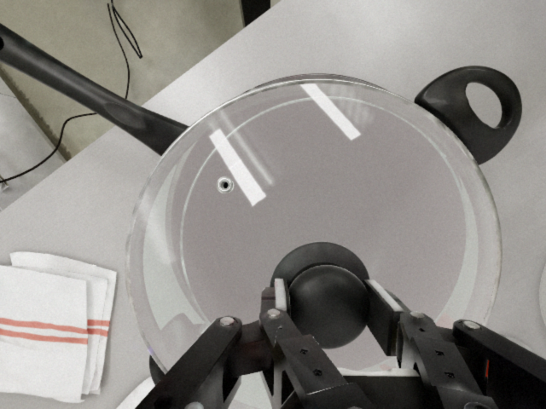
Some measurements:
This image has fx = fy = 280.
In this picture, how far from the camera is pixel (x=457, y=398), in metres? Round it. Roughly 0.07 meters
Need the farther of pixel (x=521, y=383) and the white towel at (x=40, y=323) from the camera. The white towel at (x=40, y=323)
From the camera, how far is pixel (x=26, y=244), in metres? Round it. Roughly 0.35 meters
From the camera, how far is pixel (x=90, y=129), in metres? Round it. Roughly 1.21 meters
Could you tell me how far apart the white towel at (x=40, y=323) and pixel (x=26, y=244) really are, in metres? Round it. Roughly 0.10 meters
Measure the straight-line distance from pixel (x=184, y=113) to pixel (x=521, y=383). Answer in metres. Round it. Roughly 0.34 meters
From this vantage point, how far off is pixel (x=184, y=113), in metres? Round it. Roughly 0.33 meters
